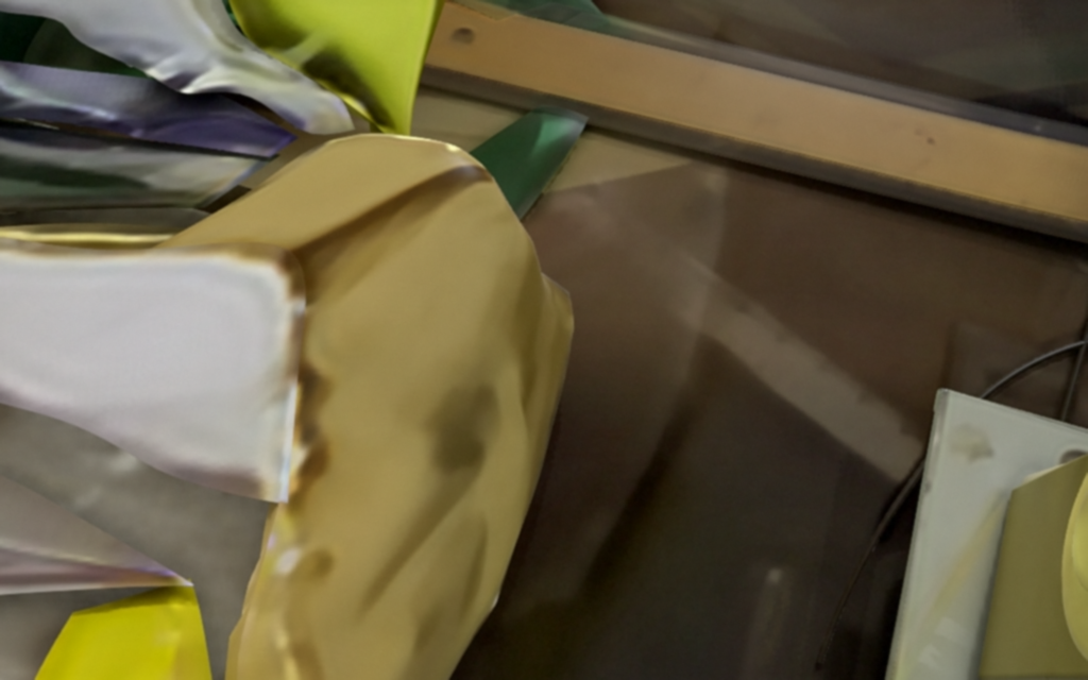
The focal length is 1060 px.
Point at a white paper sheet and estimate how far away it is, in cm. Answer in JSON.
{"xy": [163, 317], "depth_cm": 39.1}
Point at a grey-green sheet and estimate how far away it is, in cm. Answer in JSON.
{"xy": [40, 154], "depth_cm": 42.9}
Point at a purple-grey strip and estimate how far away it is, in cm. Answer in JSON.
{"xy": [119, 101], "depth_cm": 42.9}
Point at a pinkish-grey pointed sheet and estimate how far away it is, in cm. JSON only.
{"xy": [82, 553], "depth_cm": 40.1}
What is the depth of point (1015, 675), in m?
0.379
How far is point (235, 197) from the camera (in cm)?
46.6
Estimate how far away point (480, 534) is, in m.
0.400
